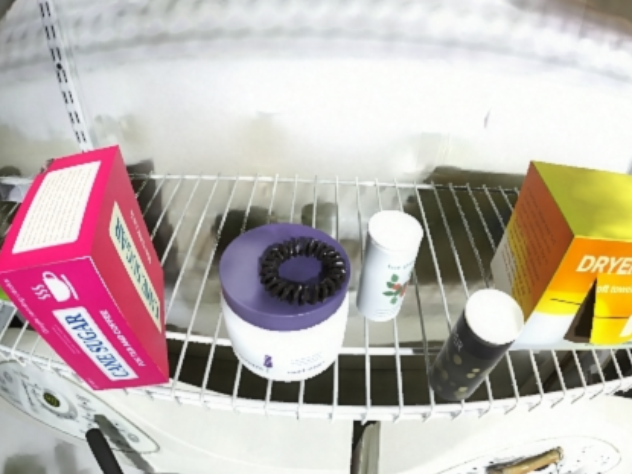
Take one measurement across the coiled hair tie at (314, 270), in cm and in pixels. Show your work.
Real size ≈ 5.3 cm
Opposite edges: (260, 278), (345, 266)
Size in the image = √((345 − 260)² + (278 − 266)²) = 86 px
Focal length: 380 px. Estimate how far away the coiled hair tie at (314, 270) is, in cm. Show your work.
Depth = focal length × real size / size in the image = 380 × 5.3 / 86 = 23.4 cm
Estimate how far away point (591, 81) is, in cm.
36.2
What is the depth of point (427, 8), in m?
0.347
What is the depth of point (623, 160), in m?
0.426
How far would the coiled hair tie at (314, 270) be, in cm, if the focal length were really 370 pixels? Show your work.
Depth = focal length × real size / size in the image = 370 × 5.3 / 86 = 22.8 cm
